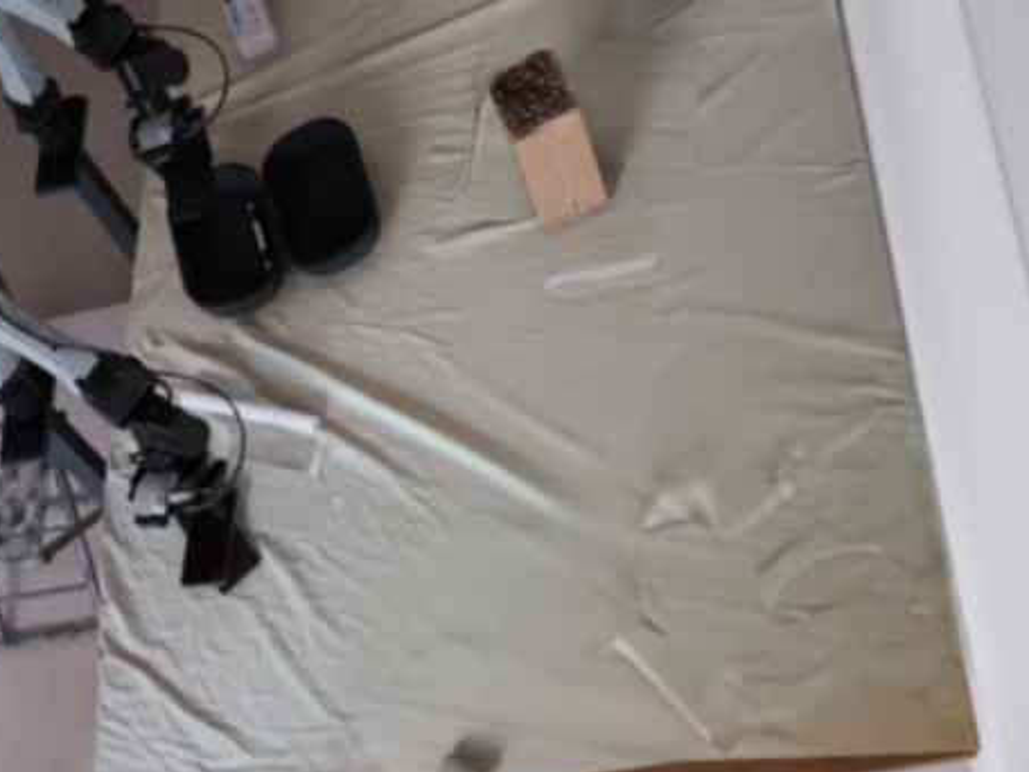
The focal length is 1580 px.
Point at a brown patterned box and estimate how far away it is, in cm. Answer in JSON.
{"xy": [551, 163], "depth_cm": 231.0}
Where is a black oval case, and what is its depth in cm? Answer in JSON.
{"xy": [330, 215], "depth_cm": 255.4}
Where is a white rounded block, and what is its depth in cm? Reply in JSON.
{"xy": [242, 14], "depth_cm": 280.3}
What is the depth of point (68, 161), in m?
2.779
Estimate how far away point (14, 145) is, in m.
3.688
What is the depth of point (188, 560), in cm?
231.5
